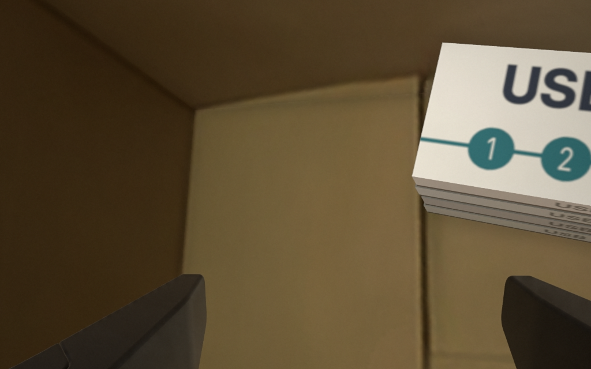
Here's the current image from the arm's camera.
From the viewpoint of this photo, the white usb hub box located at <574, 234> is 281 mm away.
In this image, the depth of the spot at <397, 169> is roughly 339 mm.
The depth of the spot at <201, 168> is 385 mm.
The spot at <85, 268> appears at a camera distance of 289 mm.
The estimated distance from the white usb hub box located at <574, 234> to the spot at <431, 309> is 83 mm.
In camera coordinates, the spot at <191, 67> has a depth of 337 mm.
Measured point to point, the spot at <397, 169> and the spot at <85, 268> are 183 mm apart.
